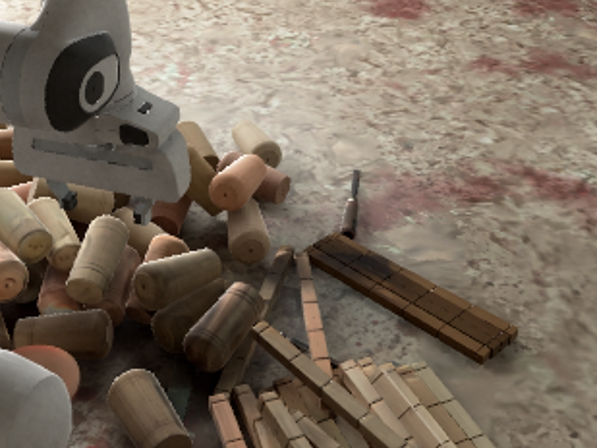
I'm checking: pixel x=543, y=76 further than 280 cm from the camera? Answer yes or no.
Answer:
No
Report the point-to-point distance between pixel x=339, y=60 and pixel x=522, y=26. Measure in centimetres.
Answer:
About 56 cm
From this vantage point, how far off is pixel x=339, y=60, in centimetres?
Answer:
About 207 cm
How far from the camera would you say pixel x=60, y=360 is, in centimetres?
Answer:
About 108 cm
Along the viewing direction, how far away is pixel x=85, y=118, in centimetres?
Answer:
About 79 cm
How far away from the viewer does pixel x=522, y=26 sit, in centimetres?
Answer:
About 229 cm
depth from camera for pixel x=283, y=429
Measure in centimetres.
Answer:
About 107 cm
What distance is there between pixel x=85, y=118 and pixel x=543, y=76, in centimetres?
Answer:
About 150 cm
